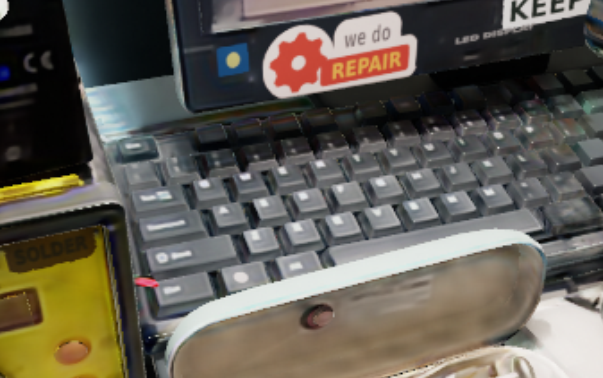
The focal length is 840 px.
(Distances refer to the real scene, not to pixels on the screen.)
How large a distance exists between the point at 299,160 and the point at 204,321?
13.6 centimetres

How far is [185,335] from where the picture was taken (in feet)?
0.970

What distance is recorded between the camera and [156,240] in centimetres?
36.6

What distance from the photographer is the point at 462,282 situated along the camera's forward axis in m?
0.354

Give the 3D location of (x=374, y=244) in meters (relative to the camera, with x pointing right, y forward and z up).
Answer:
(0.032, 0.369, -0.025)

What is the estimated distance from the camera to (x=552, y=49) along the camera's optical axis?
0.412 m

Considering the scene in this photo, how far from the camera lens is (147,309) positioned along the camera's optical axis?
34.3 centimetres

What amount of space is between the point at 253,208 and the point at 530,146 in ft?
0.487

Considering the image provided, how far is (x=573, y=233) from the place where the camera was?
0.385m

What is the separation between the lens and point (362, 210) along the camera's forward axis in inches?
15.39

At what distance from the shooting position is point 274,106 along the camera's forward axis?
0.484m

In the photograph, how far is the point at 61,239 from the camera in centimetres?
26.4

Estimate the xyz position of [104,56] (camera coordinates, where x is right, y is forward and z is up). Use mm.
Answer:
(-145, 629, 97)

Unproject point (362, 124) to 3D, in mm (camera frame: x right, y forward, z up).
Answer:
(32, 437, 33)

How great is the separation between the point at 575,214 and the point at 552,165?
3.7 centimetres
